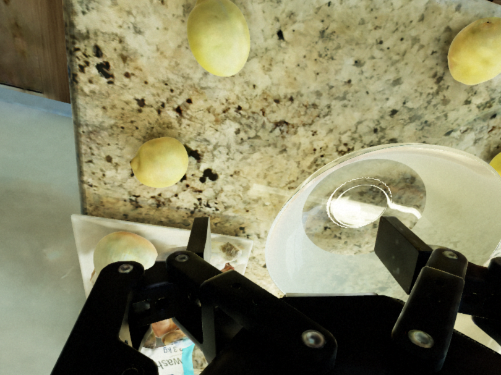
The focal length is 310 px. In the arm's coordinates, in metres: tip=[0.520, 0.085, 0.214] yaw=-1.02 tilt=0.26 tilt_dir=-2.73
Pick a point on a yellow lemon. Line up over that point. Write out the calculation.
Yellow lemon: at (230, 41)
Where the gripper would land: (267, 85)
Offset right in the image ≈ -0.041 m
Offset up in the image ≈ 0.054 m
Image right, in the arm's axes = (cos(yaw), sin(yaw)) = (cos(-1.02), sin(-1.02)) = (0.523, -0.852)
Image up, in the arm's axes = (-sin(yaw), cos(yaw)) = (0.852, 0.523)
Move = offset right × image right + offset up × image up = -0.041 × (0.523, -0.852) + 0.054 × (0.852, 0.523) = (0.025, 0.063) m
Goal = tip + move = (0.520, 0.085) + (0.025, 0.063) = (0.545, 0.148) m
Length of the move = √(0.025² + 0.063²) = 0.068 m
Already lined up (within 0.02 m)? 0.068 ≥ 0.02, so no
